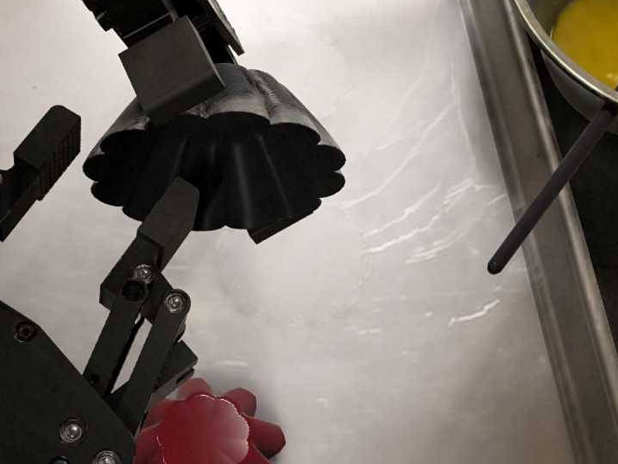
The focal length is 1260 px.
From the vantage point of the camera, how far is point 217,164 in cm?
33.7

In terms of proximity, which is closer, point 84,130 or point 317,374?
point 317,374

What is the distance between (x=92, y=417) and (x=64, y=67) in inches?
13.05

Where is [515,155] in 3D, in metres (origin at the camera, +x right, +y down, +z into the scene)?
(0.095, -0.035, 0.580)

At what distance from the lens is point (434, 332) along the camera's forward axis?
0.535 metres

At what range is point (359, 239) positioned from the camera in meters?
0.554

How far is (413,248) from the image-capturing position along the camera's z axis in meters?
0.555

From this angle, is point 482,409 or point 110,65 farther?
point 110,65

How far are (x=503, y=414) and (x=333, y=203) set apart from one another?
0.392 feet

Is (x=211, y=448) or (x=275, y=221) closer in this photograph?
(x=275, y=221)

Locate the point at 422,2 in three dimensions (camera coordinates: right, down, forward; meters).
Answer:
(0.057, -0.115, 0.631)

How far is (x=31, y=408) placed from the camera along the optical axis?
277 millimetres

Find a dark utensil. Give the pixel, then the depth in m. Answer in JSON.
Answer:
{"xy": [586, 139], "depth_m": 0.508}

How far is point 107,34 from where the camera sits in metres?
0.595

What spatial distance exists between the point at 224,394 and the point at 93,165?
0.655 ft

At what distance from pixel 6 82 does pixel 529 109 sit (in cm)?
23.8

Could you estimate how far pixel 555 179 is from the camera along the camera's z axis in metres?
0.476

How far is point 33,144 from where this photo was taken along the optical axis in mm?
308
